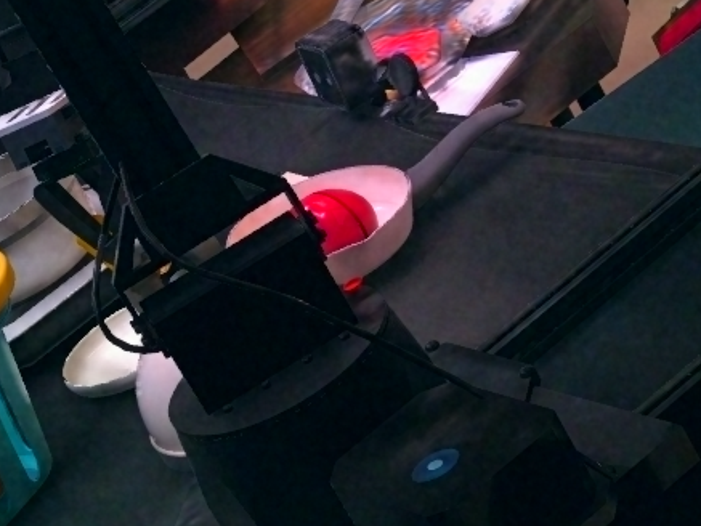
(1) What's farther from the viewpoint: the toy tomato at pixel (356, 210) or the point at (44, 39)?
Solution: the toy tomato at pixel (356, 210)
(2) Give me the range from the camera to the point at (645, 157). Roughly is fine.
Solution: 7 ft
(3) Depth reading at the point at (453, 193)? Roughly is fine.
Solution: 7 ft
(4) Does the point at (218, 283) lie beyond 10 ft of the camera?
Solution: no
